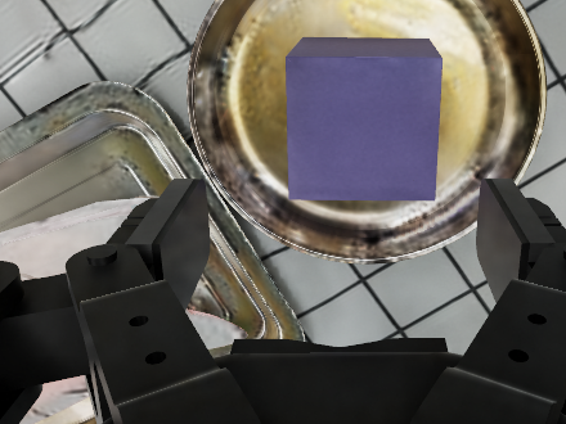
Question: Work out how much the end effector should move sideways and vertically to point at the purple cube at <392, 112>. I need it in mm. Just the number. Positive means right and down.
Answer: [16, -10]

Question: Work out how much the end effector should move sideways and vertically to point at the surface at <472, 4>. I need it in mm. Just the number. Count right and down as positive.
Answer: [50, -40]

Question: How much farther forward along the gripper's pointing direction is the purple cube at <392, 112> than the fingertips, in mm? Just the number.
Answer: 57

Question: Would a 400 millimeters advance of the TCP along its approach vector fall short of the surface at <118, 118>?
Answer: Nope

Question: How far should I advance the hand so its fingertips are level with the surface at <472, 4>, in mm? Just the number.
Answer: 108

Question: Which way should I jog the tool to line it up with the surface at <118, 118>, left or right?
Answer: left

